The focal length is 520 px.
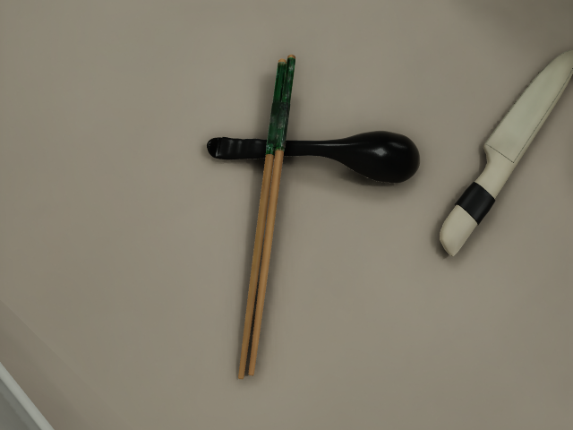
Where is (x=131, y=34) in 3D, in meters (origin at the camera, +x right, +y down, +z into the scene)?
(-0.129, -0.149, 0.433)

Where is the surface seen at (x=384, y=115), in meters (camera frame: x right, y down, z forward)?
(0.078, -0.080, 0.416)

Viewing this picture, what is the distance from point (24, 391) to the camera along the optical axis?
35.8 cm

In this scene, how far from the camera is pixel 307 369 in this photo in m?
0.364

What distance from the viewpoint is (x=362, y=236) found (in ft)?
1.279

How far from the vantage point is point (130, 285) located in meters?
0.378

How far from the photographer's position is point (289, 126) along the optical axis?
413mm

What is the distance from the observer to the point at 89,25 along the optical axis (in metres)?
0.435

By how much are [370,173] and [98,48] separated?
24.5cm

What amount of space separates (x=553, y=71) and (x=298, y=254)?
25.5 cm

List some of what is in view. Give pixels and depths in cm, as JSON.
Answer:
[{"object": "black spoon", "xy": [397, 152], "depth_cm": 38.2}, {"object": "wooden chopsticks", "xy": [282, 93], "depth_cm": 39.6}, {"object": "white knife", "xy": [455, 226], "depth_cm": 37.9}]

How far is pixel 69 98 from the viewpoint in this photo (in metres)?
0.417

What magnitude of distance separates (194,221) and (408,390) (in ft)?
0.639

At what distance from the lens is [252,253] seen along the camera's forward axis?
0.386 meters

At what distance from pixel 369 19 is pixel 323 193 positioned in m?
0.160

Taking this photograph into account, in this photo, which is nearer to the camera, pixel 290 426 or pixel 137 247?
pixel 290 426

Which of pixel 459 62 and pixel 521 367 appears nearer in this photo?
pixel 521 367

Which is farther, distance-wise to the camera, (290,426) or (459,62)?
(459,62)
